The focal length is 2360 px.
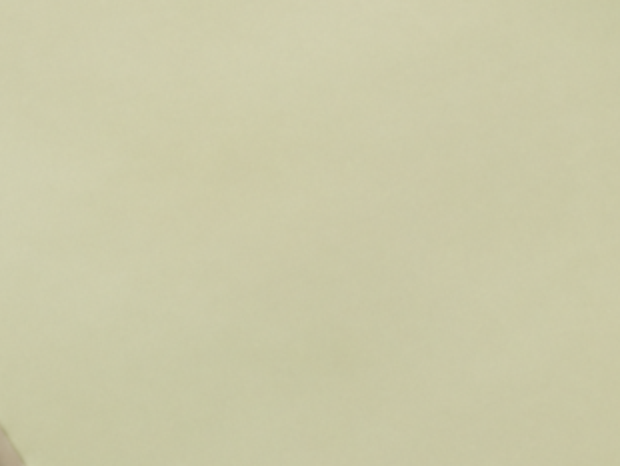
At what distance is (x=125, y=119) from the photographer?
366 millimetres

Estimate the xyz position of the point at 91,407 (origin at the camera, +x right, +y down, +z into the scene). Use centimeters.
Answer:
(-3.0, 2.4, 32.1)

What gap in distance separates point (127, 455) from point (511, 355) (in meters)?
0.053

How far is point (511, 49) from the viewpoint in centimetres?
36.7

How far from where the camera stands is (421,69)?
0.366 meters

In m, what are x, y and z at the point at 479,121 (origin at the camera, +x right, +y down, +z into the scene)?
(0.026, -0.017, 0.355)

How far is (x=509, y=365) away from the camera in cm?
31.7

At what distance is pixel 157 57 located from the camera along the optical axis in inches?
14.81

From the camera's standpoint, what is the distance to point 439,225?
0.339 meters

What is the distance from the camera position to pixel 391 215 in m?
0.342

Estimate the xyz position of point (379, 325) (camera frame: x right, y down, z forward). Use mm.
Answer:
(10, 13, 326)

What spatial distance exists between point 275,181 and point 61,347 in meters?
0.043

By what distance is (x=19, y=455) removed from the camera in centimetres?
31.7

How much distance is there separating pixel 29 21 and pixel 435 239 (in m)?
0.089

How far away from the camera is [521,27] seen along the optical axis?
371 mm

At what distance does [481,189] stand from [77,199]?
60 mm
